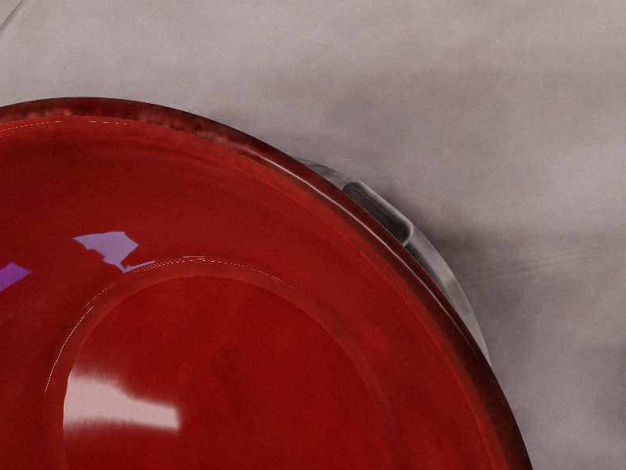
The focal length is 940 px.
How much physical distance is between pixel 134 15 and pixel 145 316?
77 mm

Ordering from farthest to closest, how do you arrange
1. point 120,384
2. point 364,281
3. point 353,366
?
point 120,384
point 353,366
point 364,281

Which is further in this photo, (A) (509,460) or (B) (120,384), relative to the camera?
(B) (120,384)

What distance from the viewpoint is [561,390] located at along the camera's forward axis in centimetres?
21.7

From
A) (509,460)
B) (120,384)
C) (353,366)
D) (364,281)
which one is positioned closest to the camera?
(509,460)

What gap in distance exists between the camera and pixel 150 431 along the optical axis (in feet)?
0.72

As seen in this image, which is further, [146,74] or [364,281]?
[146,74]

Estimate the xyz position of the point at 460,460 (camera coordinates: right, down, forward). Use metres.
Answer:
(0.028, 0.042, 0.178)

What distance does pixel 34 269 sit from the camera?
210 mm

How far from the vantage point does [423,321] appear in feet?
0.47

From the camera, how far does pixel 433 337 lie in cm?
14.3

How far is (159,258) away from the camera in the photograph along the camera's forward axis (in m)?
0.21

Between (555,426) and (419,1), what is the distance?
0.10 m

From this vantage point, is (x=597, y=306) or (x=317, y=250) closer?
(x=317, y=250)

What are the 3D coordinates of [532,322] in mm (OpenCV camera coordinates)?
(50, 20, 217)

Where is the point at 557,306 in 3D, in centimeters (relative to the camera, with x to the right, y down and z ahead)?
(5.5, 1.6, 21.5)

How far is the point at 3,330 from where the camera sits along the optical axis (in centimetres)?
21.7

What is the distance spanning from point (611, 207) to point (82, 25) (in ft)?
0.45

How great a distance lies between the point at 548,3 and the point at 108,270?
4.49 inches

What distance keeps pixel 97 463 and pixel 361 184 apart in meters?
0.09

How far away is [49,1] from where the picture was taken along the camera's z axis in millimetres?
243

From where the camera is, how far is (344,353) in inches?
7.94

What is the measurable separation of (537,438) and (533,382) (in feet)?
0.04
